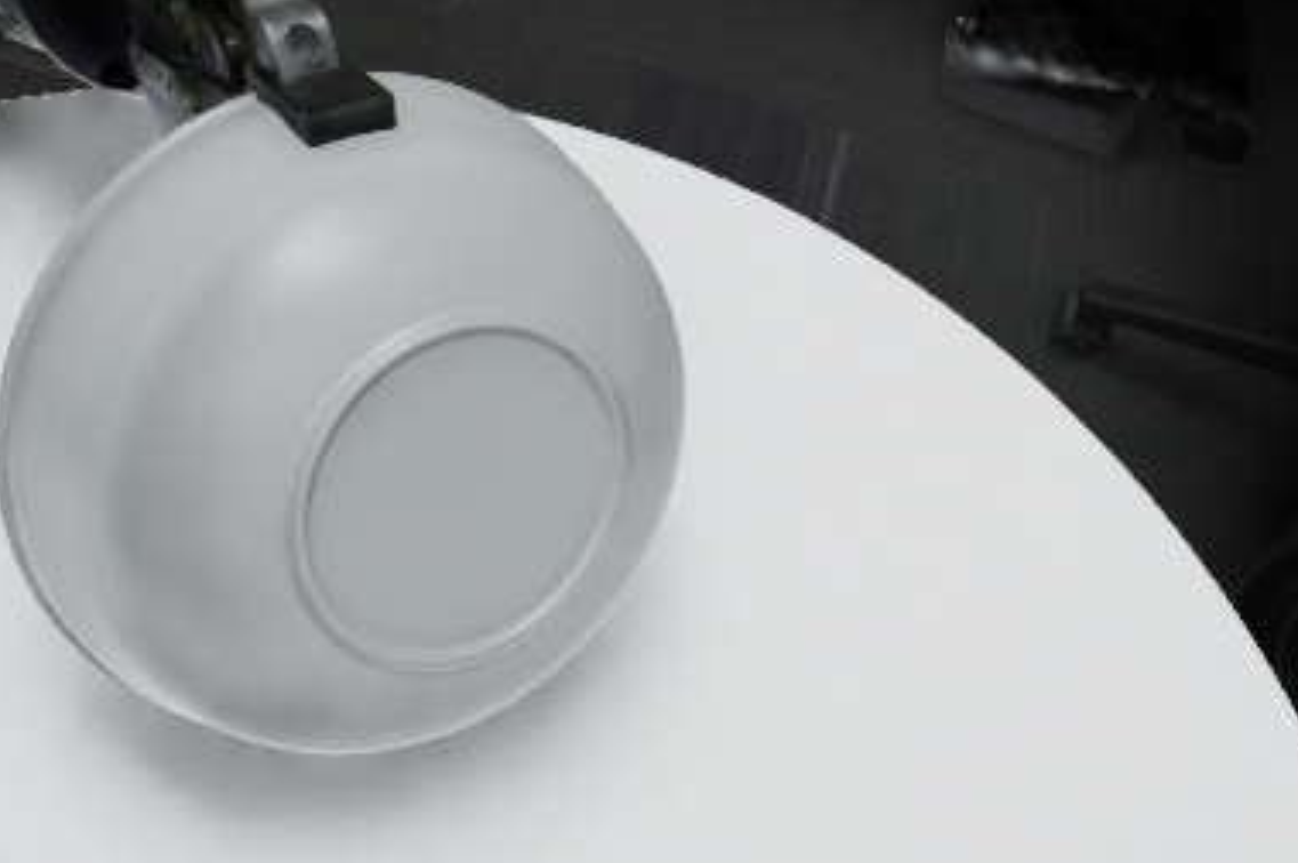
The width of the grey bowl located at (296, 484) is 155 mm.
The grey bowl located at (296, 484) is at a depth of 356 mm.
